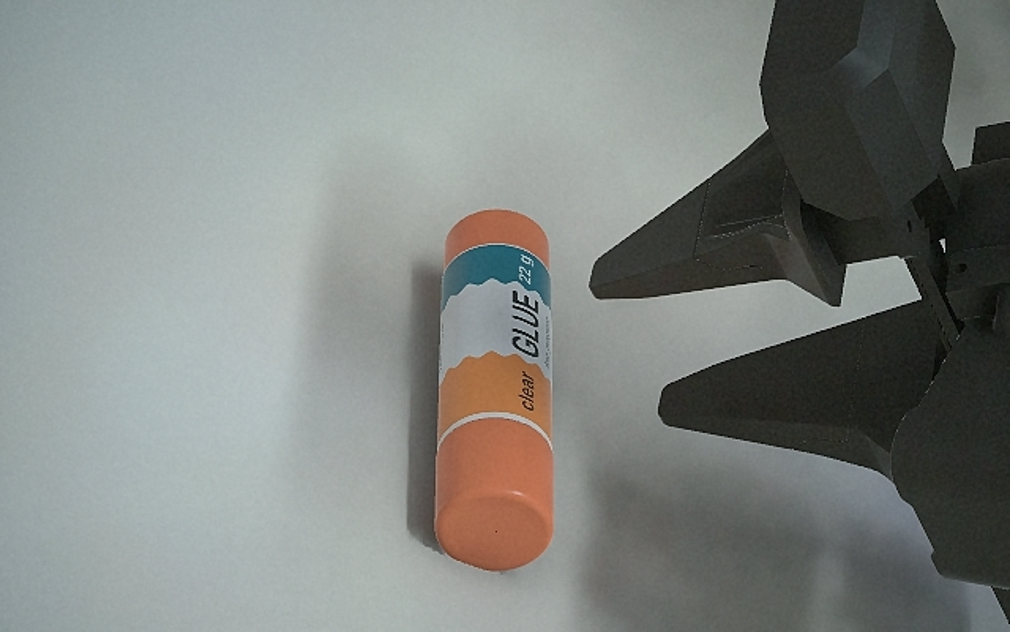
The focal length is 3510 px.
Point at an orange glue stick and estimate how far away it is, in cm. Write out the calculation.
Location: (508, 272)
Edges: (440, 329), (551, 329)
Size in the image = 551 − 440 = 111 px
Physical size ≈ 2.8 cm
Distance from the camera = focal length × physical size ÷ size in the image = 3510 × 2.8 ÷ 111 = 88.5 cm
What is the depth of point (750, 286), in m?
0.979
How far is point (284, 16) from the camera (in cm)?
96.8
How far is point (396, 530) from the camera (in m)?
0.844
